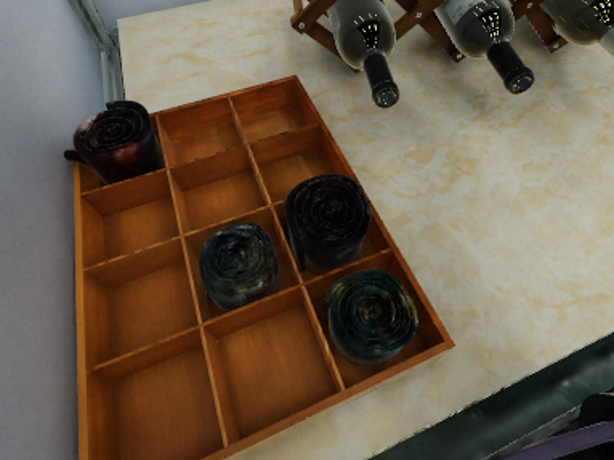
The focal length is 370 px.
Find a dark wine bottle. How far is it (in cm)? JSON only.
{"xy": [475, 7], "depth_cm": 45.0}
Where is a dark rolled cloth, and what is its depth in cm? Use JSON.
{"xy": [374, 332], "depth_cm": 27.7}
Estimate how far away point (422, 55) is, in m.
0.570
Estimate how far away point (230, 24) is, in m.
0.623
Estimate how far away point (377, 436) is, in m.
0.285
